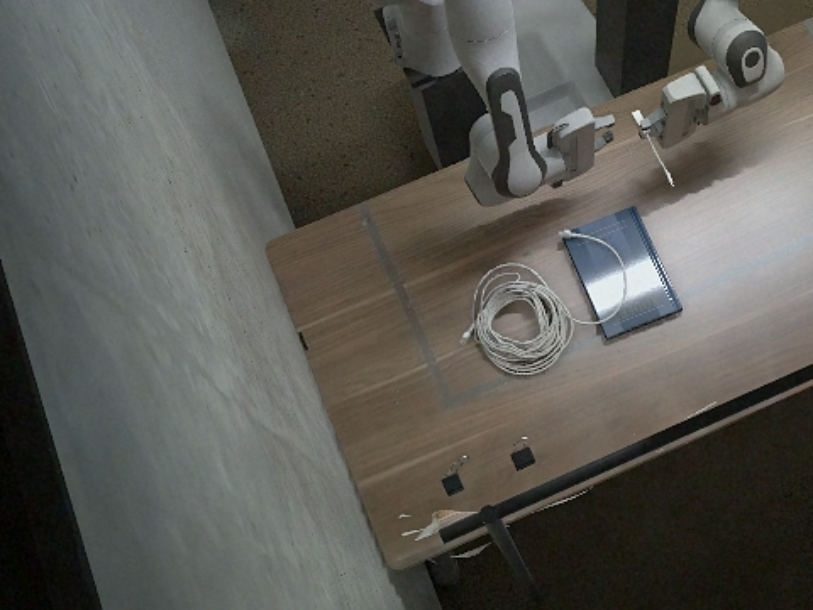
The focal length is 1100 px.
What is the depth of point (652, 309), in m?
2.169
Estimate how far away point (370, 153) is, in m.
3.270
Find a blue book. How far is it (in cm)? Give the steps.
Location: (644, 268)
Endpoints: (598, 218), (645, 325)
Size in pixels = sqrt((645 - 598)^2 + (325 - 218)^2) = 117 px
Real size ≈ 24.2 cm
Distance from the camera = focal length * real size / size in pixels = 1100 * 24.2 / 117 = 227.5 cm
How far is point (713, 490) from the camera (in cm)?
292.7
